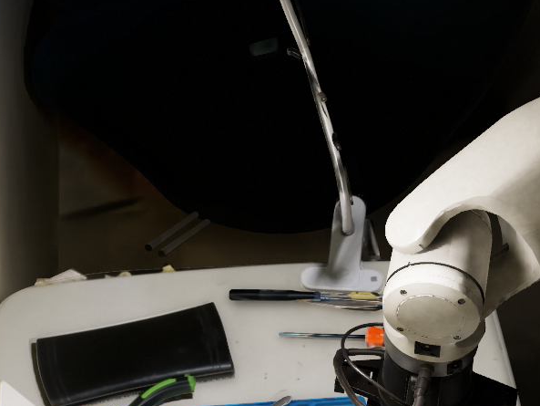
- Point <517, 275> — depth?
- ~6.8 feet
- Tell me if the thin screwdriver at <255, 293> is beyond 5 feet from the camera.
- yes
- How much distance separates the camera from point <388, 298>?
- ~6.6 feet
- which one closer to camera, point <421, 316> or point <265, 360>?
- point <421, 316>
